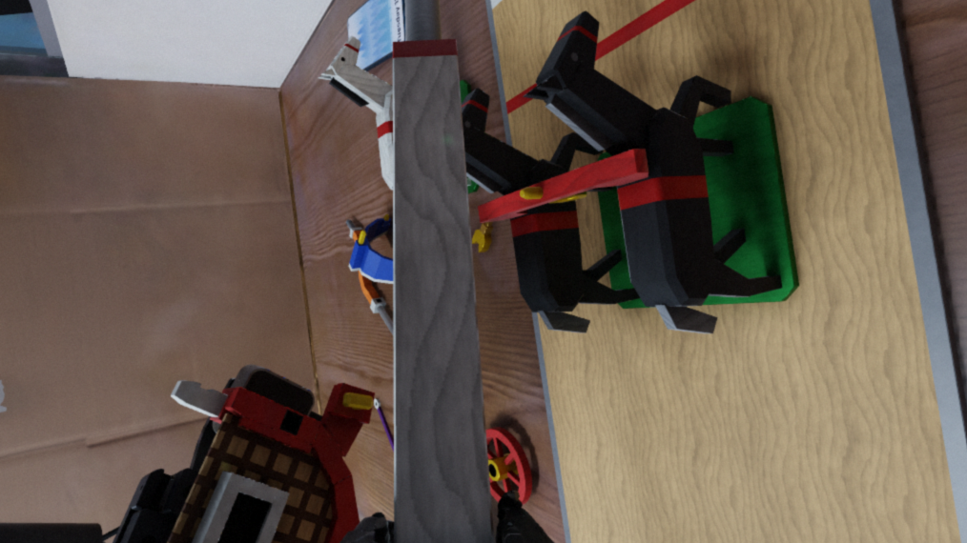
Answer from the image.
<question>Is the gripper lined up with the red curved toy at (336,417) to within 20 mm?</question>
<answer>no</answer>
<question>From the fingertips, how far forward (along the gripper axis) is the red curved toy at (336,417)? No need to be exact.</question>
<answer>4 in</answer>
